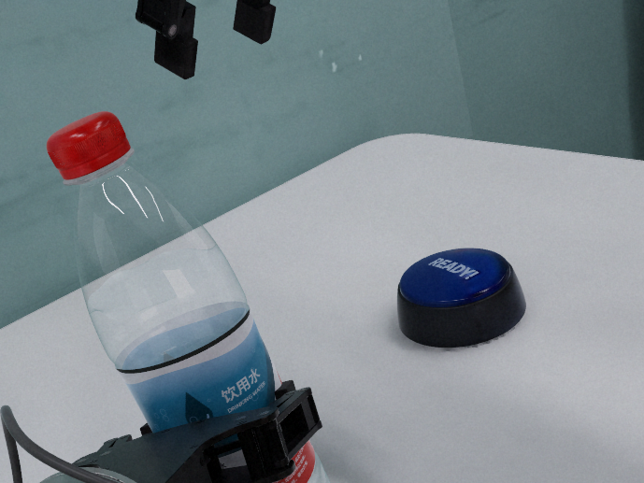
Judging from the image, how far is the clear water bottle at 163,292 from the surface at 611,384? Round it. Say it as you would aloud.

twenty-eight centimetres

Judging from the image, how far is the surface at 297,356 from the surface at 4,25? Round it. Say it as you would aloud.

thirty-nine centimetres

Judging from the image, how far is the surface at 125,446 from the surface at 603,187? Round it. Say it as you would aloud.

fifty-one centimetres

